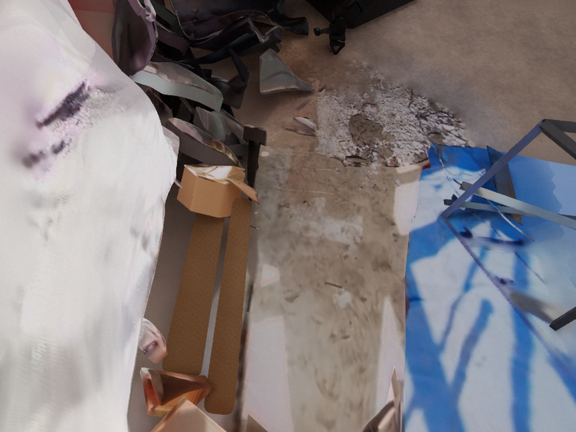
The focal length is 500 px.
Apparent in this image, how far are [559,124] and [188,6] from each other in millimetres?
1526

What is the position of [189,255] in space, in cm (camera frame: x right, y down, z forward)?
(-31.2, 12.5, 157.5)

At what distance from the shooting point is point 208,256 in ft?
5.146

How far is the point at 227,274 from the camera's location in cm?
153.1

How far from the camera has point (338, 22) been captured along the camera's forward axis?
2.130 metres

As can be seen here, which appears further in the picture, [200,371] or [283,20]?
[283,20]

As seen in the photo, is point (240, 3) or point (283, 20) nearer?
point (240, 3)

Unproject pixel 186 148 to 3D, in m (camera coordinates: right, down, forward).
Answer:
(-0.327, -0.218, 1.599)

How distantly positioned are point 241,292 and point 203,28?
44.08 inches

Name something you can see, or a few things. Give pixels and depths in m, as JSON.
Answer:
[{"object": "grey creased panel", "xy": [282, 75], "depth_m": 2.014}]

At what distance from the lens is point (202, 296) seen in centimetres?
155.4

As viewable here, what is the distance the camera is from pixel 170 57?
6.663 feet

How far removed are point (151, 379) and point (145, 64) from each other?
881mm

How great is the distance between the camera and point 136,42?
1459 mm

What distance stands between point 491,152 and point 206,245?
117.1cm

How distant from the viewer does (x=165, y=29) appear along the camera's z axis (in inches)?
74.33

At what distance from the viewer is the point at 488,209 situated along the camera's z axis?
1792 millimetres

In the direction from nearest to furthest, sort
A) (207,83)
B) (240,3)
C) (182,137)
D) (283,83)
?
(182,137) → (207,83) → (283,83) → (240,3)
